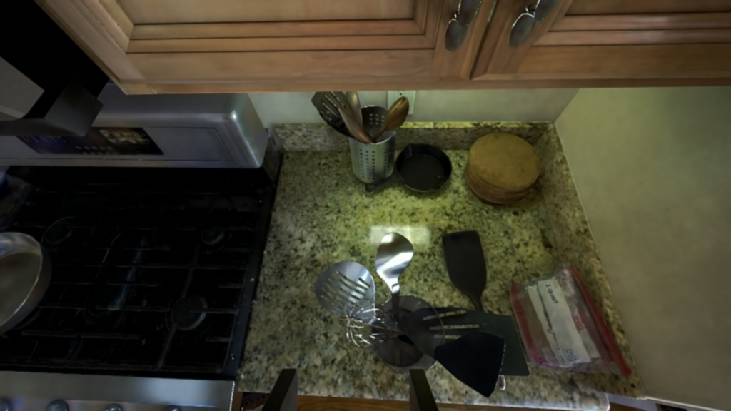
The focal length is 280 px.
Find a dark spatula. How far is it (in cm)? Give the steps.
Location: (477, 362)
Opposite edges: (458, 380), (488, 333)
Size in pixels = √((488 − 458)² + (380 − 333)²) = 56 px
Actual size ≈ 7.9 cm
Distance = focal length × actual size / size in pixels = 280 × 7.9 / 56 = 39.5 cm
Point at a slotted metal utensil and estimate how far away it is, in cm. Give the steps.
Location: (346, 270)
Opposite edges: (314, 288), (374, 288)
Size in pixels = 374 − 314 = 60 px
Actual size ≈ 10.1 cm
Distance = focal length × actual size / size in pixels = 280 × 10.1 / 60 = 47.1 cm
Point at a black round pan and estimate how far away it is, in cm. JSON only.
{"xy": [427, 171], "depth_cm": 81.7}
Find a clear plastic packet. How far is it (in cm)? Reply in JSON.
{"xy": [568, 332], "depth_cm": 55.0}
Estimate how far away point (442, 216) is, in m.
0.76
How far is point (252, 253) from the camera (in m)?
0.72
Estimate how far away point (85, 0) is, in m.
0.22
